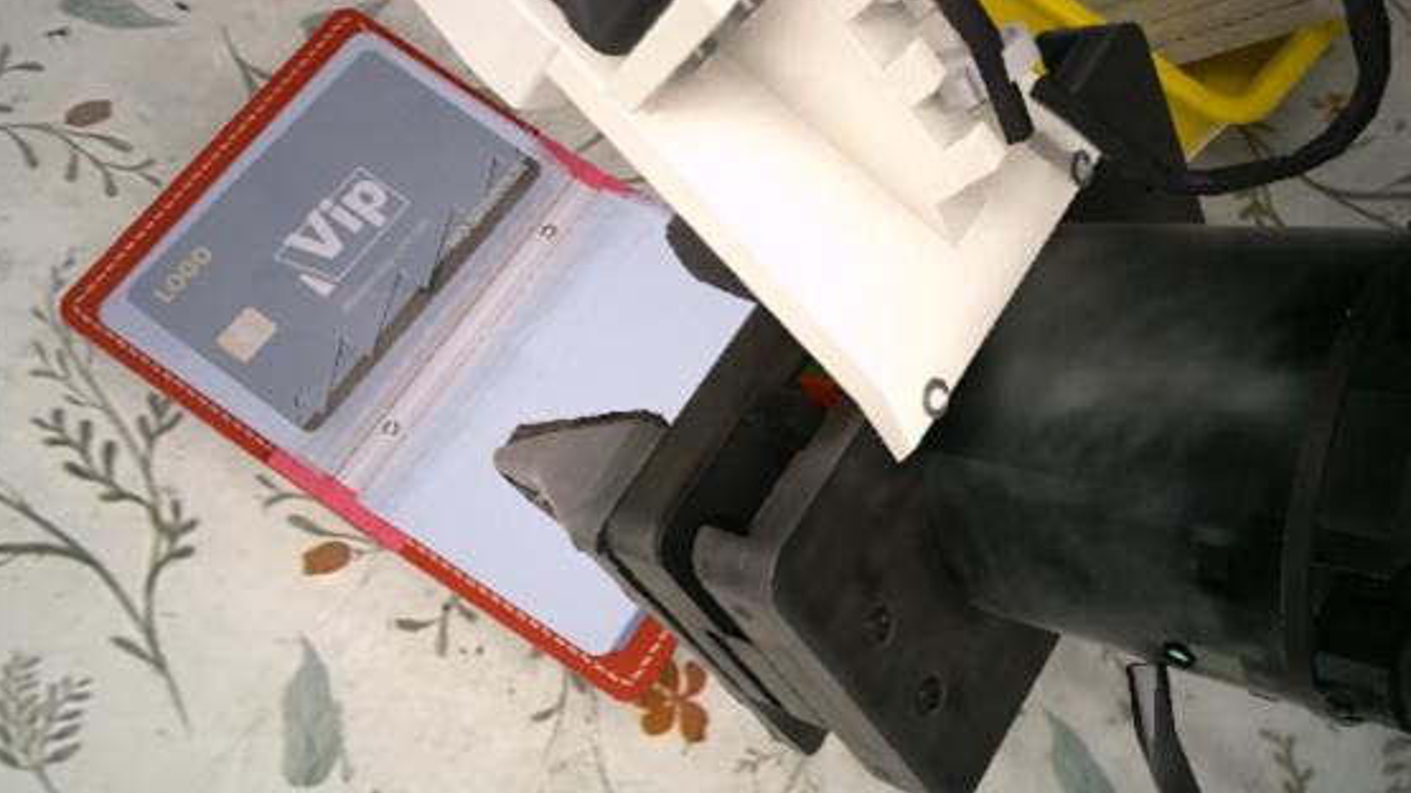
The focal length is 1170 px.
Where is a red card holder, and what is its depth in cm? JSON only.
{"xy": [575, 331], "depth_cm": 25.9}
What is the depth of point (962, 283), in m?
0.142
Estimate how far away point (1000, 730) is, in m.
0.177
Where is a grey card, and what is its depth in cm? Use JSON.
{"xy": [486, 224], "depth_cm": 27.3}
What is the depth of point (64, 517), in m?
0.255
